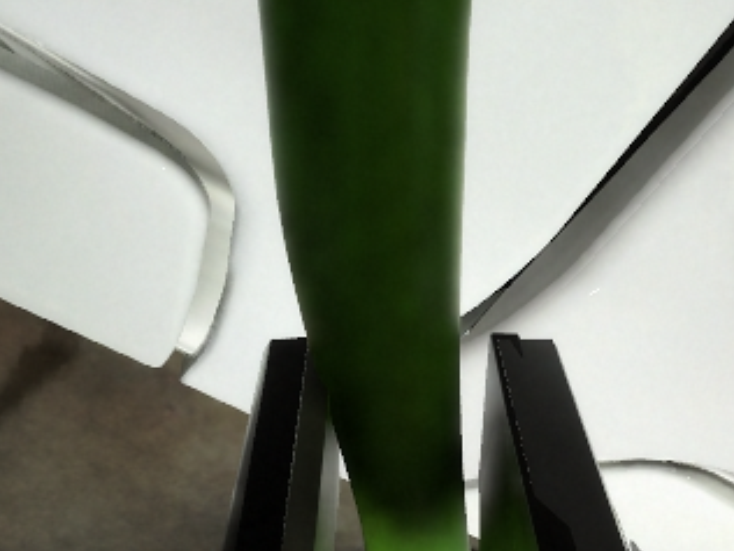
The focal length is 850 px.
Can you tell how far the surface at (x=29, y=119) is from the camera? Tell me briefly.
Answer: From the viewpoint of this photo, the surface at (x=29, y=119) is 236 mm away.
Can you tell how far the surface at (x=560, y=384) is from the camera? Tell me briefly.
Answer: From the viewpoint of this photo, the surface at (x=560, y=384) is 78 mm away.
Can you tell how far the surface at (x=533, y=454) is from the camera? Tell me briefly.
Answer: From the viewpoint of this photo, the surface at (x=533, y=454) is 70 mm away.
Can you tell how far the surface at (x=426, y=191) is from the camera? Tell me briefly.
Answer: From the viewpoint of this photo, the surface at (x=426, y=191) is 65 mm away.
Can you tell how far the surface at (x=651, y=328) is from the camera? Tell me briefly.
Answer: From the viewpoint of this photo, the surface at (x=651, y=328) is 256 mm away.
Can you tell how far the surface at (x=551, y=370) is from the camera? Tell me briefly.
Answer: From the viewpoint of this photo, the surface at (x=551, y=370) is 80 mm away.
